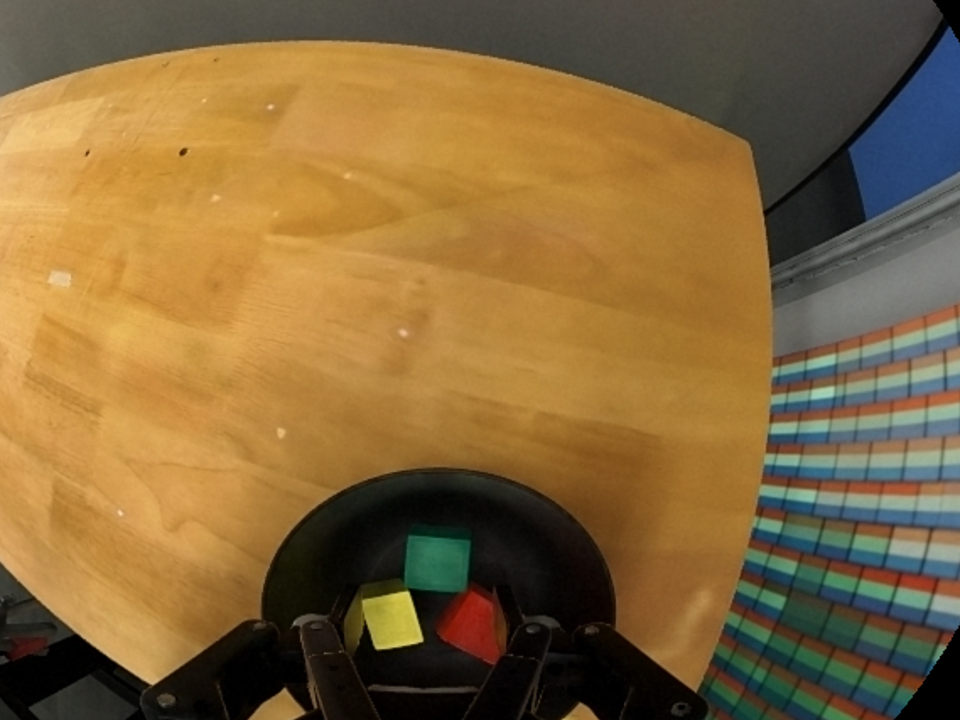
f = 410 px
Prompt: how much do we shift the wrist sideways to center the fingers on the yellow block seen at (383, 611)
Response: My estimate is 0.024 metres left.

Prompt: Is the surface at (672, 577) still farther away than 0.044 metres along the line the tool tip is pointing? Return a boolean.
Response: true

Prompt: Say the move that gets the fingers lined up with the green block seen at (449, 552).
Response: Just 0.011 metres right and 0.008 metres up.

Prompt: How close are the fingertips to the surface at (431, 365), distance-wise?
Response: The fingertips are 0.138 metres from the surface at (431, 365).

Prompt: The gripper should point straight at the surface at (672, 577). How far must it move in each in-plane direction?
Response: Needs 0.164 metres right and 0.039 metres down to point at the surface at (672, 577).

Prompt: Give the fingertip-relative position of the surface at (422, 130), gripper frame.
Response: The move is 0.007 metres left, 0.293 metres up and 0.099 metres forward.

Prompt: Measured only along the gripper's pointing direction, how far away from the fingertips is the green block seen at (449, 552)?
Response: Around 0.042 metres to go.

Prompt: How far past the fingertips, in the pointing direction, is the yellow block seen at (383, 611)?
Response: 0.035 metres more.

